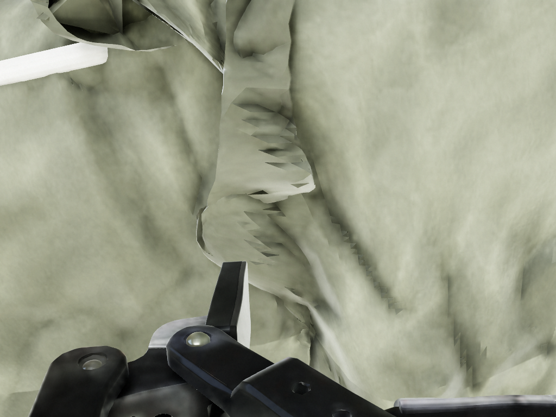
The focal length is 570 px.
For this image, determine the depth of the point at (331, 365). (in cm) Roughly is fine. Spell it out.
Thirty centimetres.
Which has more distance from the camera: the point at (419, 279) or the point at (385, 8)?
The point at (419, 279).
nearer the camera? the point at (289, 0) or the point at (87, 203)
The point at (289, 0).
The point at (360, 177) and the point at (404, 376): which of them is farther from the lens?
The point at (404, 376).
